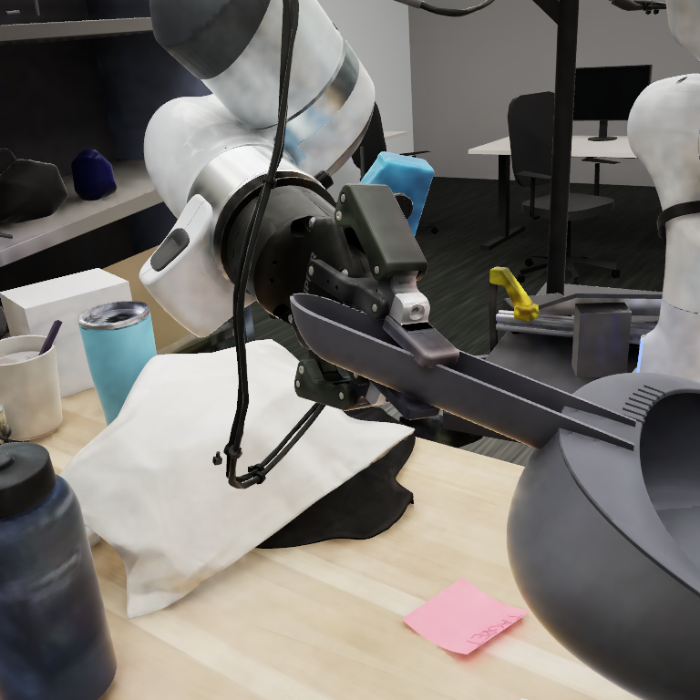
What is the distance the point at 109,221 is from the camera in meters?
1.618

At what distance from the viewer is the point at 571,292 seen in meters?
1.380

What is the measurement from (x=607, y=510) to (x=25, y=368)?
32.97 inches

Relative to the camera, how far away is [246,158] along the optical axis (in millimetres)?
470

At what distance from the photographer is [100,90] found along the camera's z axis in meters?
2.017

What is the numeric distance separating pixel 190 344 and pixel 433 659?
1391 mm

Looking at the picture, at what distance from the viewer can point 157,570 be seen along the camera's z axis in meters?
0.674

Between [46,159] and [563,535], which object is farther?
[46,159]

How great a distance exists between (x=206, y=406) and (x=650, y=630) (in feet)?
1.753

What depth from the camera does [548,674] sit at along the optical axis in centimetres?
58.4

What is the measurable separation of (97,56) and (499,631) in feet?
6.206

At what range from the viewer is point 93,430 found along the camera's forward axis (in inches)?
39.74

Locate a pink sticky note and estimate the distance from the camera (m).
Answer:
(476, 611), 0.650 m

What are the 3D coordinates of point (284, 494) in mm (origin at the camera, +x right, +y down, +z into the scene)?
(-63, 140, 715)

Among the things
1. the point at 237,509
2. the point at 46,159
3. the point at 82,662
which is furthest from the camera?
the point at 46,159

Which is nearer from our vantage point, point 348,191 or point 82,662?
point 348,191

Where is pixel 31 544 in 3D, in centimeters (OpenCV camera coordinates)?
(-21.8, 13.3, 50.4)

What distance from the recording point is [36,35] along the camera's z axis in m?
1.412
